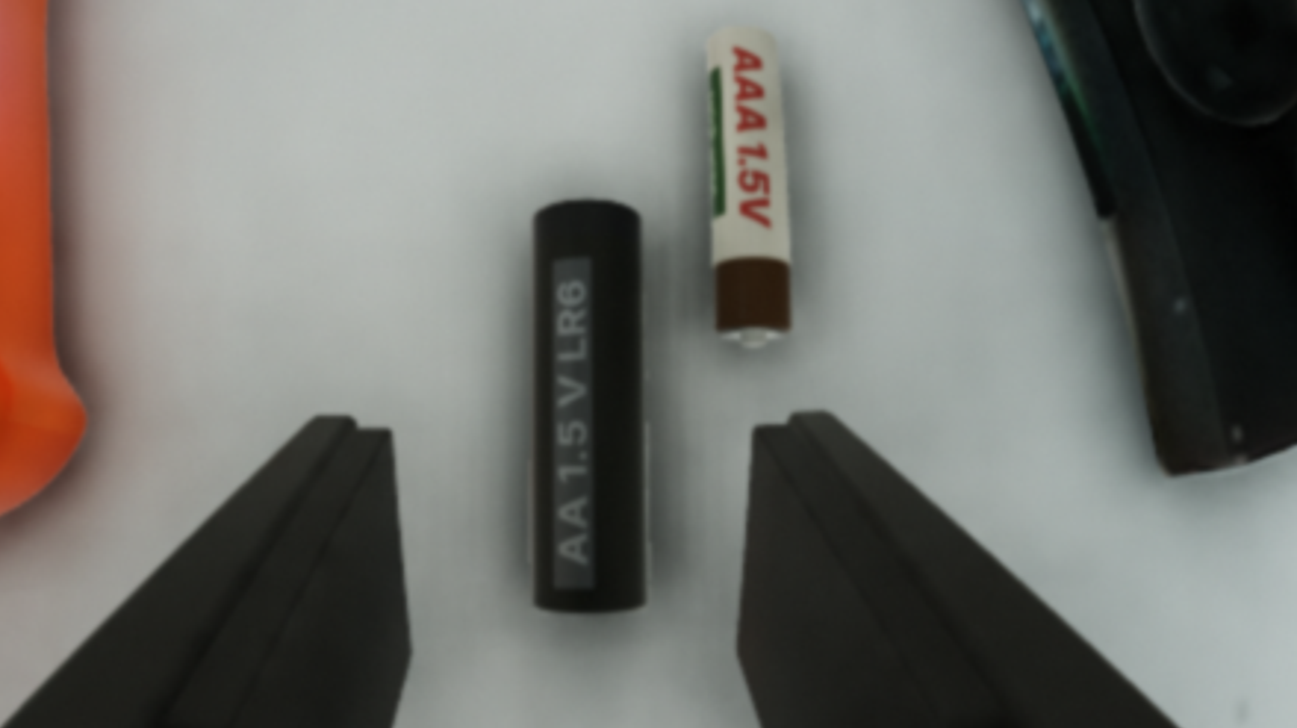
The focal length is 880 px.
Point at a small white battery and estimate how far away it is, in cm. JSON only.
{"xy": [750, 225], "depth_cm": 10.8}
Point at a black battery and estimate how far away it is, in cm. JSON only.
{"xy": [599, 558], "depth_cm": 9.5}
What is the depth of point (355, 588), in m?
0.06
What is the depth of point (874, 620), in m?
0.04
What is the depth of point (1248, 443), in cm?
9.5
